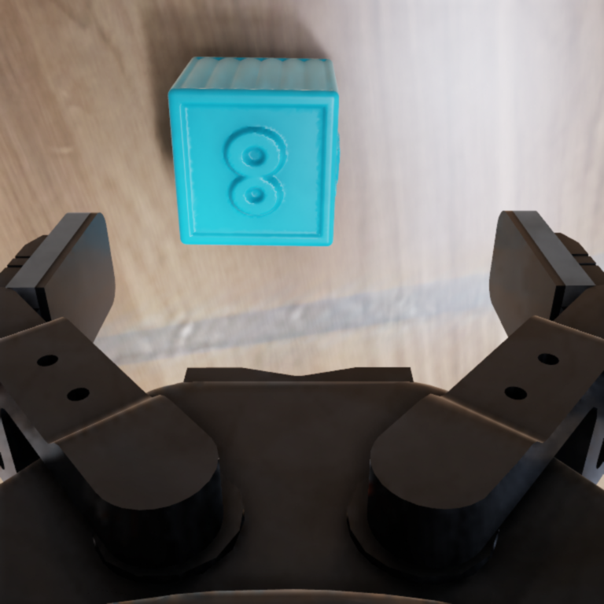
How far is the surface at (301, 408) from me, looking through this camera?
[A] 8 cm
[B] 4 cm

A

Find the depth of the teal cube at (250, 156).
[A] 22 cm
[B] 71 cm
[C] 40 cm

A

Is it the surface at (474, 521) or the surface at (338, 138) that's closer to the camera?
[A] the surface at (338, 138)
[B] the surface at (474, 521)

B

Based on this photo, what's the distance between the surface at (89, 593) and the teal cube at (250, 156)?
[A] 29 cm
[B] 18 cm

B

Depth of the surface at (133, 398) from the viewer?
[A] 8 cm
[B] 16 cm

A

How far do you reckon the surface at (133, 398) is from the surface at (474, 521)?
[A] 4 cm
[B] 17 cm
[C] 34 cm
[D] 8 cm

A

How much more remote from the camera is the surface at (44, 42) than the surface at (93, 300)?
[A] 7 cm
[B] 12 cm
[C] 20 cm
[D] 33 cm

B

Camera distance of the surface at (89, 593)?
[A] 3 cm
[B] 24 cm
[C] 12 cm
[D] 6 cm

D

